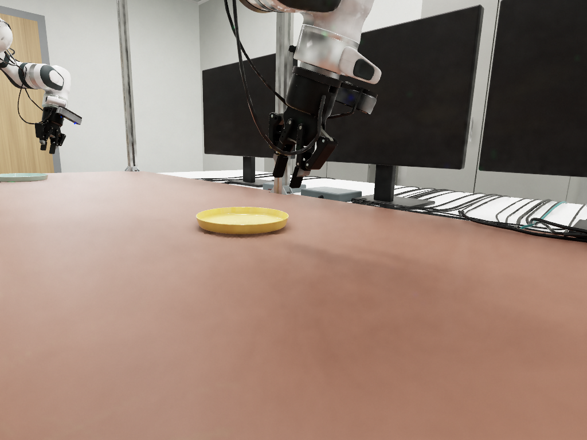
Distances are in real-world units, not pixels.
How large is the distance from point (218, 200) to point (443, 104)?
66.5 centimetres

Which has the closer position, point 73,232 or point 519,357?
point 519,357

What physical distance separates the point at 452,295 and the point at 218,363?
0.269 m

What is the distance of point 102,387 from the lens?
231mm

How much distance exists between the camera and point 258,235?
630 millimetres

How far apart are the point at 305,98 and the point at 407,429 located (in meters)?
0.438

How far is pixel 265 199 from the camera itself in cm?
105.4

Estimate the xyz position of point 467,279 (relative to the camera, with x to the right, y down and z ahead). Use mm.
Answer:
(219, 75, 443)

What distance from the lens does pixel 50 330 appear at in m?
0.299

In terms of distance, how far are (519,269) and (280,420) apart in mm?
425

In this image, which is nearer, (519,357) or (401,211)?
(519,357)

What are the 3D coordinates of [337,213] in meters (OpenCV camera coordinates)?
(0.107, -0.015, 0.857)

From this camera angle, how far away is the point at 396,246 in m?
0.583

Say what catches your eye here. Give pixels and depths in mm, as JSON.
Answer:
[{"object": "yellow plate", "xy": [258, 222], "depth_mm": 721}, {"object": "pale green plate", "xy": [44, 176], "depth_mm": 1397}]

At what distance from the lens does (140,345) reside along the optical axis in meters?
0.280

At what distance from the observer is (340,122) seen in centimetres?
115.2

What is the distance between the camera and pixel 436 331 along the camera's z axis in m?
0.314

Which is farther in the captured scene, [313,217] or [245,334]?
[313,217]
